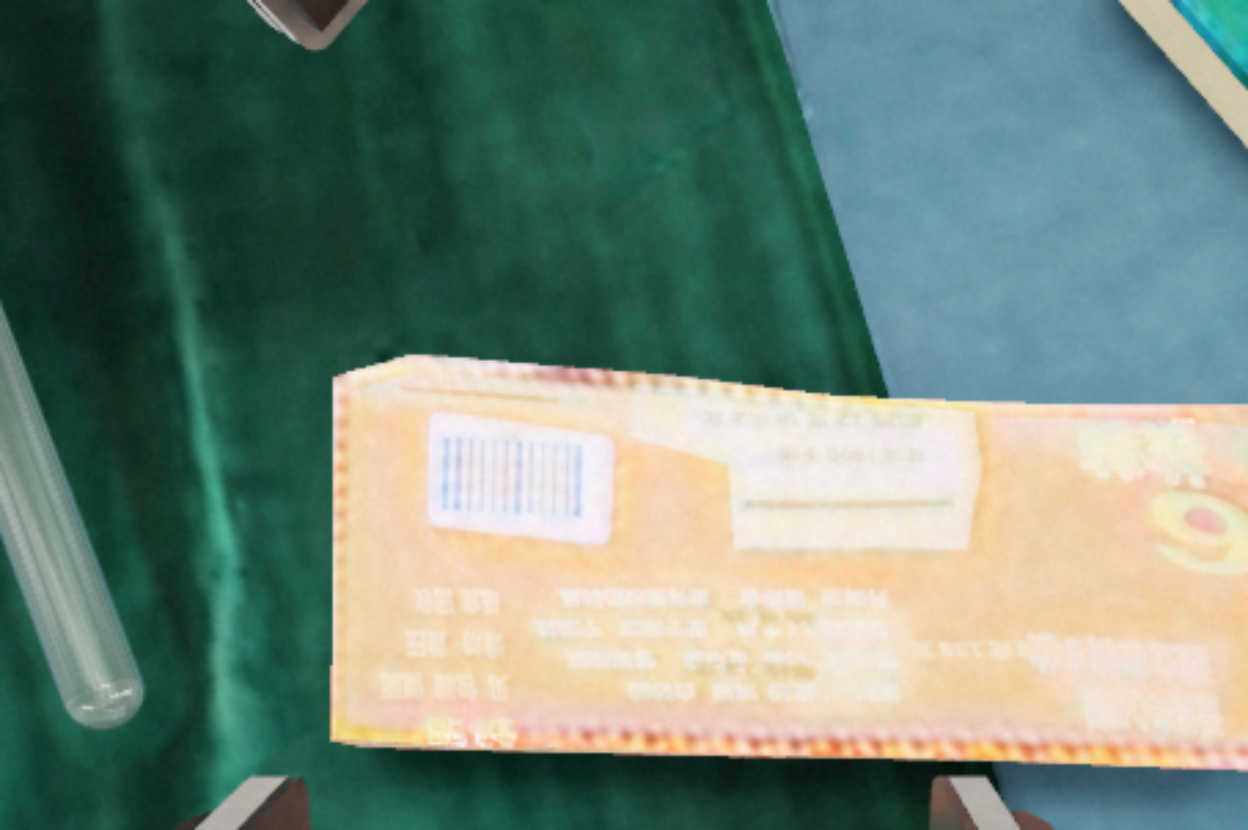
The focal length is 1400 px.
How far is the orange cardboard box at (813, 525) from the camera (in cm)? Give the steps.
Physical span ≈ 8.5 cm
Edge pixels: (808, 758), (817, 393)
Span in pixels = √((817 − 808)² + (758 − 393)²) = 365 px
Depth = focal length × physical span / span in pixels = 1400 × 8.5 / 365 = 32.6 cm
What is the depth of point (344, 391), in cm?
33.0
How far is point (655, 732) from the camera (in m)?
0.319
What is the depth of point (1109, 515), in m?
0.325
